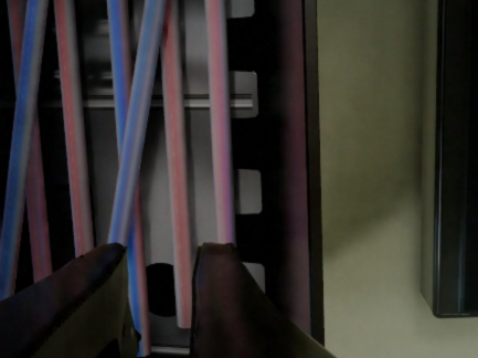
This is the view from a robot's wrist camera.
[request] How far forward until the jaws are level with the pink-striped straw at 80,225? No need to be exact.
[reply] Only counting the approach direction, the pink-striped straw at 80,225 is forward of the fingertip plane by 11 centimetres.
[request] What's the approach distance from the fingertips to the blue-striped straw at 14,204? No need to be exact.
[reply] Ignoring sideways offset, the blue-striped straw at 14,204 is ahead of the fingertips along the gripper's pointing direction by 11 centimetres.
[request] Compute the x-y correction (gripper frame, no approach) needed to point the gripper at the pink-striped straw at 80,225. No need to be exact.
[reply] In the tool frame, pointing the fingers straight at the pink-striped straw at 80,225 calls for a shift of 4 centimetres left and 6 centimetres down.
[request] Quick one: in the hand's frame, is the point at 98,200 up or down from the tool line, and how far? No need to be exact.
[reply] In the gripper's own frame, the vertical correction needed to align with the point at 98,200 is 5 centimetres down.
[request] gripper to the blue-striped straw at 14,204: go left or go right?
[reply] Relative to my fingers, the blue-striped straw at 14,204 is on my left.
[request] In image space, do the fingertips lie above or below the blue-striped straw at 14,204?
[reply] The fingertips appear below the blue-striped straw at 14,204 in the image.
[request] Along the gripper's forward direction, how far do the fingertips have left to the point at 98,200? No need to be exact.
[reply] The along-axis distance from the fingertips to the point at 98,200 works out to 12 centimetres.
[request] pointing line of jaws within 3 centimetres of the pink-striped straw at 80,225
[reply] No
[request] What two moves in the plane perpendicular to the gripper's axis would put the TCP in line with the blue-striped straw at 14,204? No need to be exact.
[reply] The alignment correction needed for the blue-striped straw at 14,204 in the tool frame is 6 centimetres left and 5 centimetres down.
